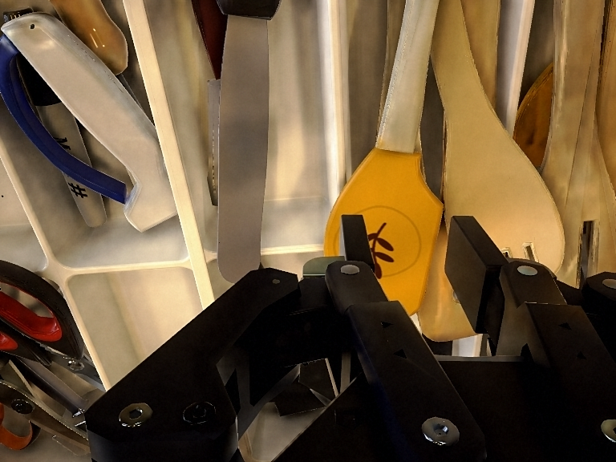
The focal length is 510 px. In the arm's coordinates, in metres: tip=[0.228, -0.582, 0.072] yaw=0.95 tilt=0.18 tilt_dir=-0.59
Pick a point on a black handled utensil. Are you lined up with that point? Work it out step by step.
Black handled utensil: pixel (237, 254)
Where the gripper would land: (362, 86)
Gap right in the image ≈ -0.073 m
Gap up in the image ≈ -0.088 m
Image right, in the arm's axes = (cos(yaw), sin(yaw)) = (cos(0.95), sin(0.95)) = (0.582, 0.813)
Image up, in the arm's axes = (-sin(yaw), cos(yaw)) = (-0.813, 0.582)
Move = gap right * image right + gap up * image up = -0.073 * (0.582, 0.813) + (-0.088) * (-0.813, 0.582) = (0.029, -0.111) m
Target = tip + move = (0.228, -0.582) + (0.029, -0.111) = (0.257, -0.693) m
Length of the move = sqrt(0.029^2 + (-0.111)^2) = 0.115 m
Lined up (within 0.02 m)? 0.115 >= 0.02, so no
